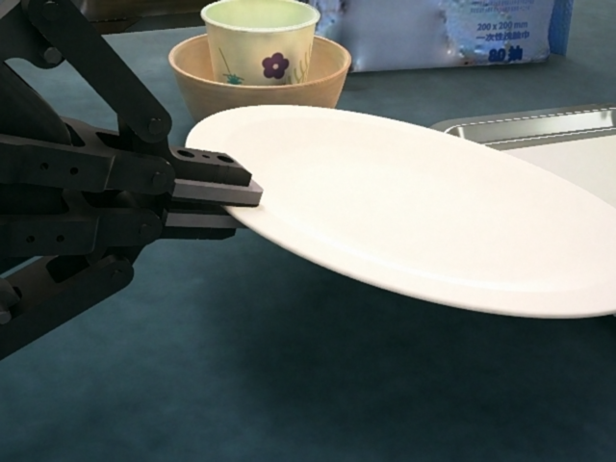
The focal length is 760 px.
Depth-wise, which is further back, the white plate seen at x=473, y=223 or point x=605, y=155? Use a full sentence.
From the camera's viewpoint, the farther of the white plate seen at x=473, y=223 and point x=605, y=155 is point x=605, y=155.
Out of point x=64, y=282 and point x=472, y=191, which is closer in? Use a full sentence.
Between point x=64, y=282 and point x=472, y=191, the lens is nearest to point x=64, y=282.
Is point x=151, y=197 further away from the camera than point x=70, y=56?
Yes.
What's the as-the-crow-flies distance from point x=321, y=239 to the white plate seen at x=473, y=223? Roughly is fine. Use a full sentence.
The distance separating point x=321, y=239 and the white plate seen at x=473, y=223 is roughly 10 cm.
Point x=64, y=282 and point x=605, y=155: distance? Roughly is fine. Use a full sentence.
The actual distance between point x=64, y=282 and point x=605, y=155 is close to 39 cm.
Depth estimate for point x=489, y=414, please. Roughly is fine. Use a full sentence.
The distance from the camera to point x=489, y=414 is 30 cm.
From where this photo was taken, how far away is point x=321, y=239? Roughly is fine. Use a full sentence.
The camera is separated from point x=321, y=239 by 27 cm.
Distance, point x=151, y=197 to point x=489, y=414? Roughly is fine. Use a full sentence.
The 3D distance between point x=151, y=197 and point x=489, y=414 comes to 16 cm.
